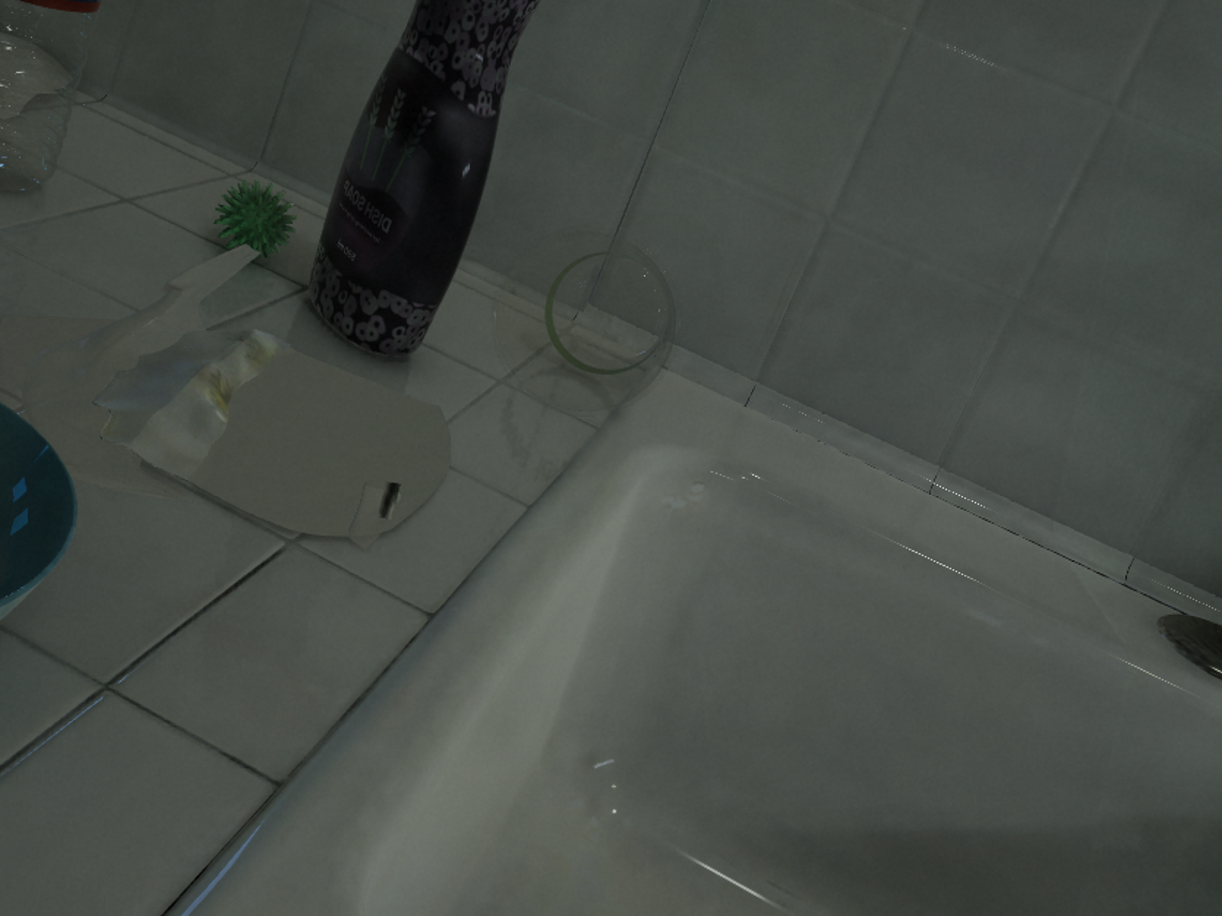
Check whether the width of the clear cylinder is under 4 centimeters.
Answer: No
Range to the water bottle at (44, 34)? Report lengths in centimetres. Just the number.
Answer: 67.6
